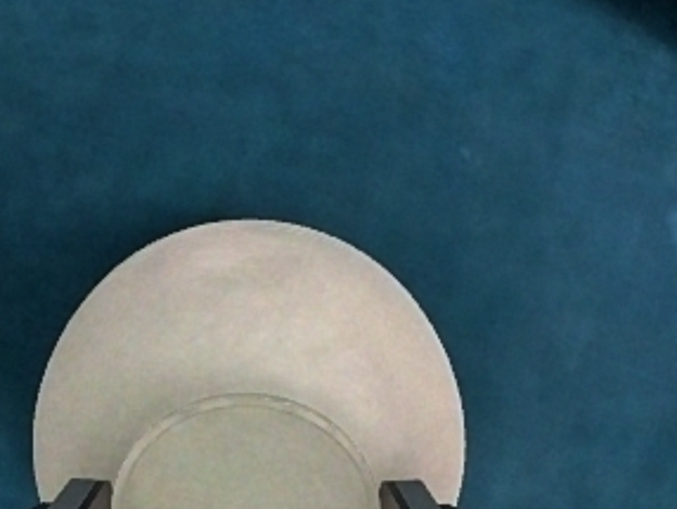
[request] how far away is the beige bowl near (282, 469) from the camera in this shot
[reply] That's 0.094 m.
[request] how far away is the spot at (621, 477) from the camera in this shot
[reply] That's 0.188 m.
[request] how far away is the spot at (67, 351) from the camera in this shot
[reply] That's 0.106 m.
